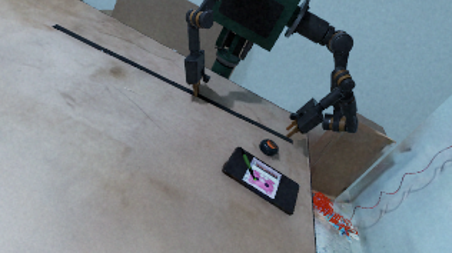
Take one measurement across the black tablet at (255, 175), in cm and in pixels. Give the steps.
Physical size ≈ 25.8 cm
Endpoints: (229, 158), (295, 201)
Apparent size = √((295 - 229)² + (201 - 158)²) = 79 px
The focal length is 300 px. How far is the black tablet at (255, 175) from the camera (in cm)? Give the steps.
Distance from the camera = focal length · physical size / apparent size = 300 · 25.8 / 79 = 98.0 cm
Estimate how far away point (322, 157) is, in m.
2.32
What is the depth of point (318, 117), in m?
1.12
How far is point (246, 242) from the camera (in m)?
0.79
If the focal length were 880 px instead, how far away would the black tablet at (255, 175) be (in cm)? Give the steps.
Distance from the camera = focal length · physical size / apparent size = 880 · 25.8 / 79 = 287.4 cm
